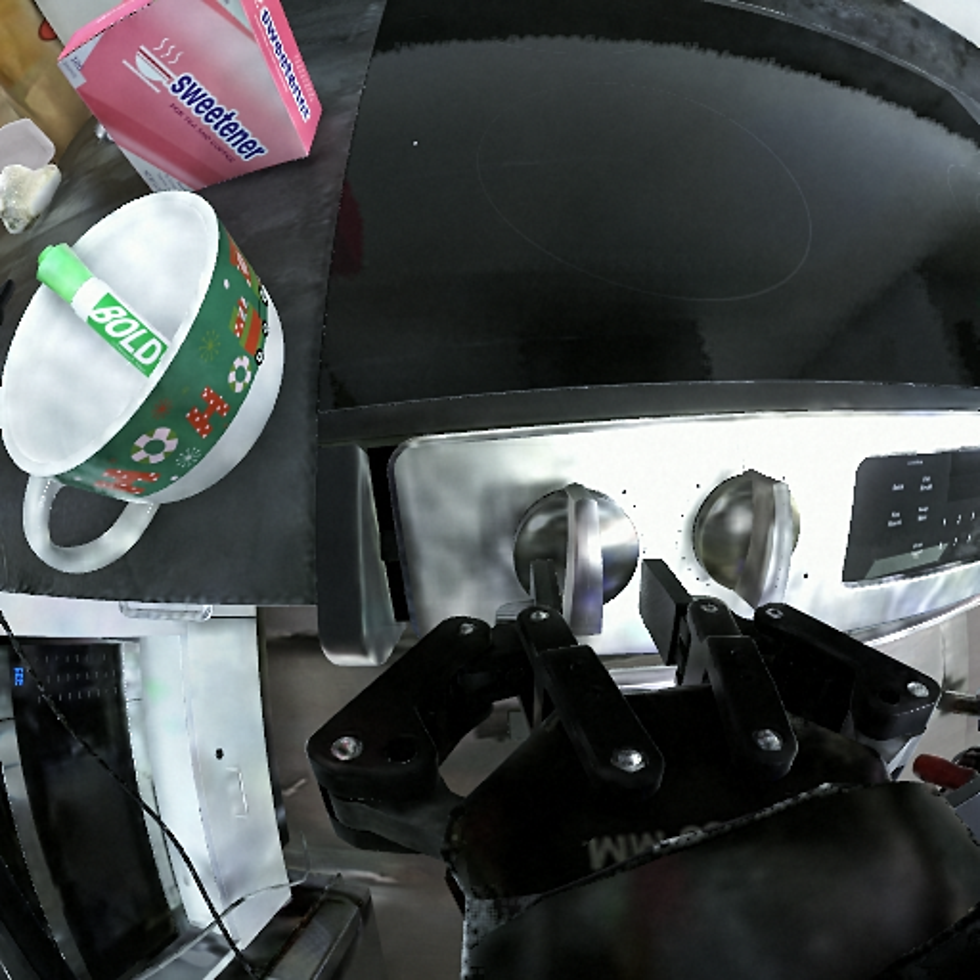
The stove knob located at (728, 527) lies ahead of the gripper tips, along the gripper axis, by 1.7 centimeters.
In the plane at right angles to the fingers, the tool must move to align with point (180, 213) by 16.4 centimeters to the left and 14.7 centimeters up.
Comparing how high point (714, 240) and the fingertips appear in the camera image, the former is higher.
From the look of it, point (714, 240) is 21.1 centimeters from the camera.
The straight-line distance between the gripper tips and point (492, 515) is 5.2 centimeters.
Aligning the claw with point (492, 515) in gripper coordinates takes 3.8 centimeters to the left and 1.6 centimeters up.
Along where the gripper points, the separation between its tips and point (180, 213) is 0.8 centimeters.
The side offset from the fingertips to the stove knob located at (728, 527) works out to 5.8 centimeters to the right.
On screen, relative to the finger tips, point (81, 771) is lower.
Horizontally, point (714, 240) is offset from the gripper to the right.
